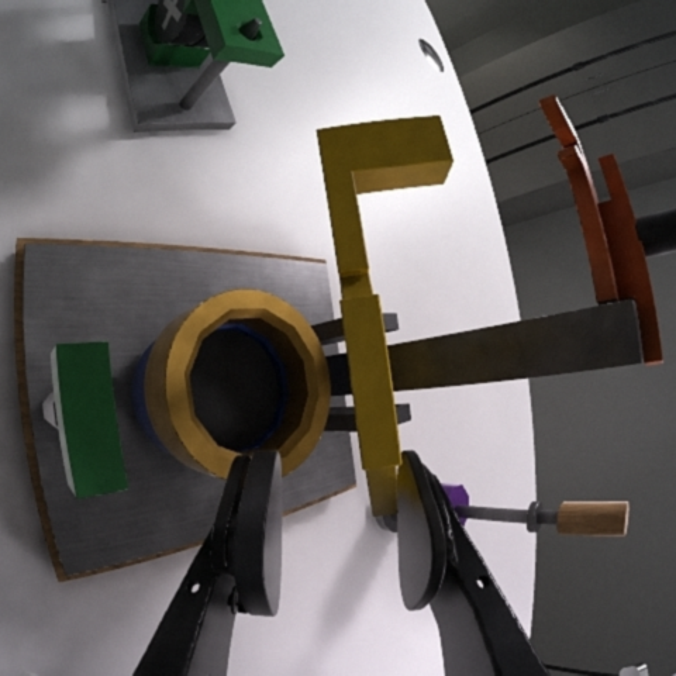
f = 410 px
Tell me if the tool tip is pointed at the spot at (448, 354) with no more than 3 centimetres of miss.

No

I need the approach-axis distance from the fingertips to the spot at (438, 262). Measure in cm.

27.9 centimetres

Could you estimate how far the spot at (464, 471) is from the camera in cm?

37.6 centimetres

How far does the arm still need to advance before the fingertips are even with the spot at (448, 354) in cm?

5.1 centimetres

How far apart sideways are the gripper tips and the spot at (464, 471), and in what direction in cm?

13.8 centimetres right

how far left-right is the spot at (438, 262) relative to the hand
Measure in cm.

11.5 centimetres right

